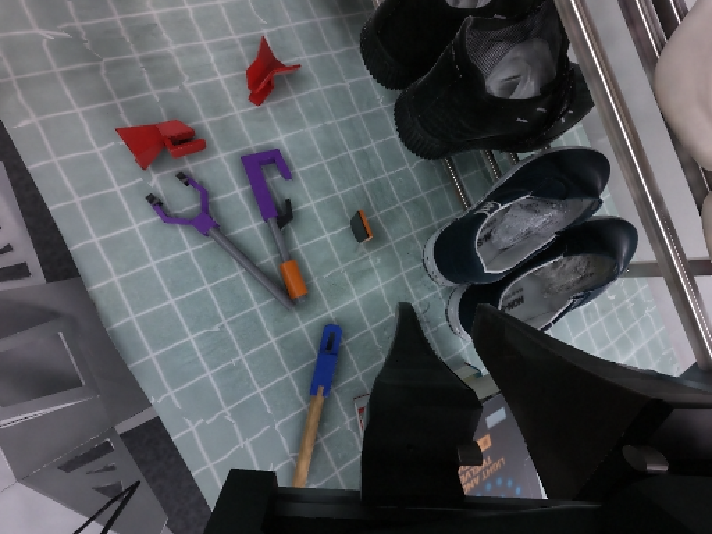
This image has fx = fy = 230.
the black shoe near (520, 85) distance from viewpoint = 231 mm
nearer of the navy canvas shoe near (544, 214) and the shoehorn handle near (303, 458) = the navy canvas shoe
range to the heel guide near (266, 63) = 291 mm
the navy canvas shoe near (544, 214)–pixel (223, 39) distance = 438 mm
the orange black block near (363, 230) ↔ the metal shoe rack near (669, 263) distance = 234 mm
